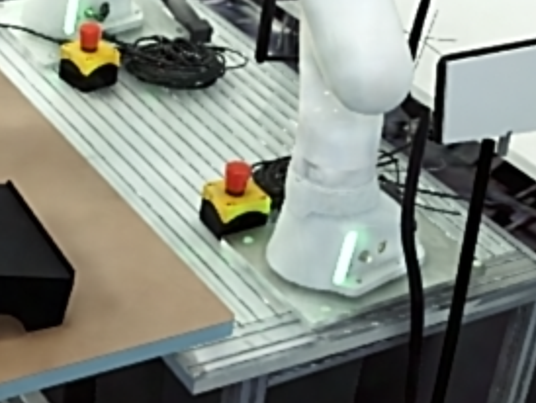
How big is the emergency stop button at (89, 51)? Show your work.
True span ≈ 11.4 cm
Endpoints: (89, 23), (89, 91)
Span in pixels = 91 − 23 = 68 px
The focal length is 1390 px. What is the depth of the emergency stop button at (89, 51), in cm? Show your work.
Depth = focal length × true span / span in pixels = 1390 × 11.4 / 68 = 233.0 cm
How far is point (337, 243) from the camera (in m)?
1.846
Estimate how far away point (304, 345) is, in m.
1.833
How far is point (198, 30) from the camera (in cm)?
253.0
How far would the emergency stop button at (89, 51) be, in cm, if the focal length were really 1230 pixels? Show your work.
Depth = focal length × true span / span in pixels = 1230 × 11.4 / 68 = 206.2 cm
